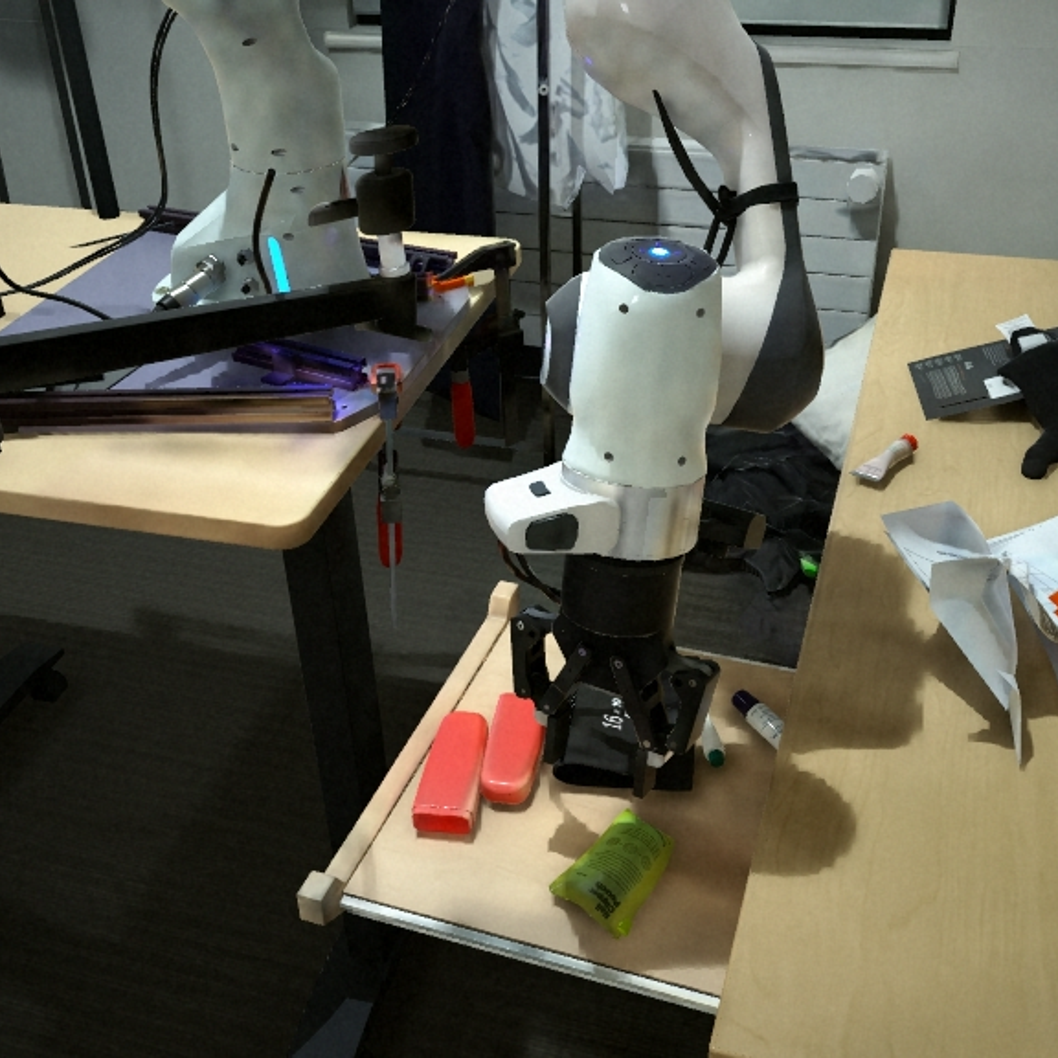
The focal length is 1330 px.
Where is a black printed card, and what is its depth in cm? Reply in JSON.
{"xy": [934, 390], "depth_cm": 132.6}
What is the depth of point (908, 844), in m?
0.82
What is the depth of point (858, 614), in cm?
102.4
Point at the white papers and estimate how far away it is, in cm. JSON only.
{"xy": [957, 564], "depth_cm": 88.6}
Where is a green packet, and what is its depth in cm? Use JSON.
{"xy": [607, 893], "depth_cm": 87.2}
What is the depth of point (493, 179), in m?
2.46
